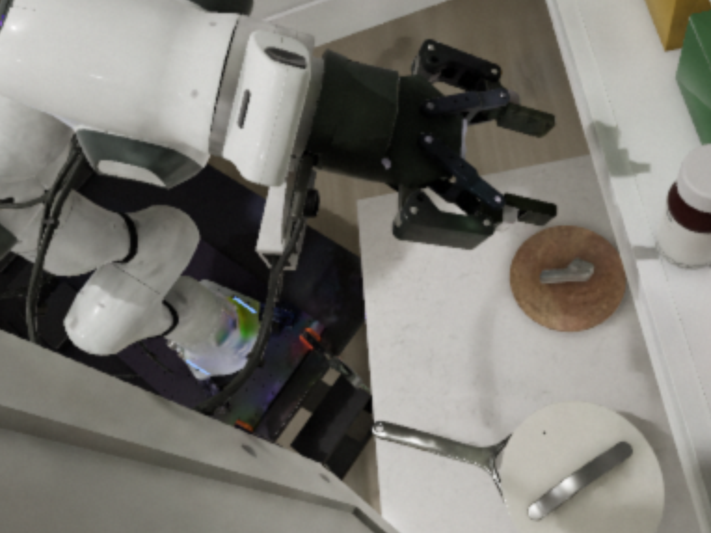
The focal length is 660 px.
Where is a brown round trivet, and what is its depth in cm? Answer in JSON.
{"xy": [577, 304], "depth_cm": 105.9}
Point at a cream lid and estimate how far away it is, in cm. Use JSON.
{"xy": [607, 491], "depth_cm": 83.5}
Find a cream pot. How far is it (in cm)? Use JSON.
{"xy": [462, 453], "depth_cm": 90.1}
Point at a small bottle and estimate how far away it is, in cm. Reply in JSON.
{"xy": [695, 239], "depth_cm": 46.6}
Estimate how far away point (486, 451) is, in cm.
89.9
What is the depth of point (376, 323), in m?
1.132
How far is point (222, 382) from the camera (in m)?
1.318
